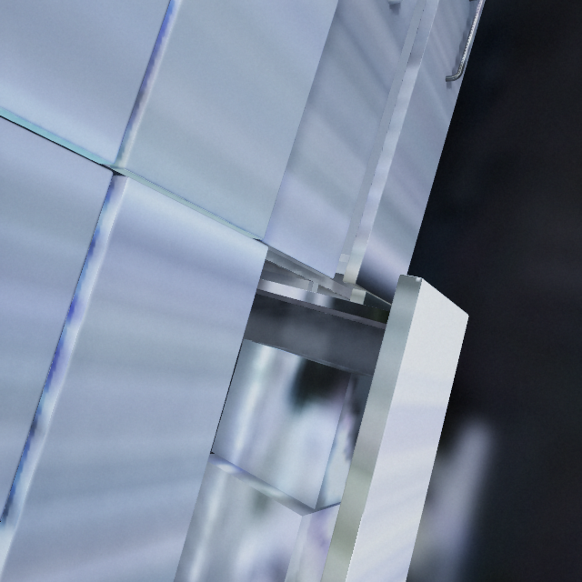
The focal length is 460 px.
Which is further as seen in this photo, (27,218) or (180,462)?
(180,462)

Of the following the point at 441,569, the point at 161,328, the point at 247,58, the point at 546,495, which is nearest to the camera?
the point at 161,328

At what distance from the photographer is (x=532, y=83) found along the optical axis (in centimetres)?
69.9

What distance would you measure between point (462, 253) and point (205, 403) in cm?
50.2

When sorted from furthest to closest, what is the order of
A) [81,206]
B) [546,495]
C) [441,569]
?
[441,569], [546,495], [81,206]

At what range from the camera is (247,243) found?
358 mm

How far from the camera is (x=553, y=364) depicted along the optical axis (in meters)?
0.600

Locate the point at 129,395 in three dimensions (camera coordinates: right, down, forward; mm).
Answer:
(-105, 67, 295)

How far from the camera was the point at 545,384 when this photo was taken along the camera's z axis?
60.0 cm

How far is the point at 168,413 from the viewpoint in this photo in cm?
32.3

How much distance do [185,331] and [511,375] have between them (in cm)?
49.1

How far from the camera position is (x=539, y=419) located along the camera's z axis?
0.594 m

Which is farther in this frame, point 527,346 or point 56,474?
point 527,346

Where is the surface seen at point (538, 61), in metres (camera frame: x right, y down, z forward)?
(0.382, -0.354, 0.701)

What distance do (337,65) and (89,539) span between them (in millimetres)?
437

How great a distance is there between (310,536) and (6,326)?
0.269 metres

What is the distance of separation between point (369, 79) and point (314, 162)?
13.0 centimetres

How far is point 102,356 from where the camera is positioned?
275 millimetres

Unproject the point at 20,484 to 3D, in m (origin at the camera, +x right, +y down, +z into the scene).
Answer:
(-0.153, 0.109, 0.257)

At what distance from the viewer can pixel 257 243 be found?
1.205 ft

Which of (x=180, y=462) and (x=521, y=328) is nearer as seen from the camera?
(x=180, y=462)

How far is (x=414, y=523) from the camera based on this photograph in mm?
386

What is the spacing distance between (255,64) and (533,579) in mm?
655
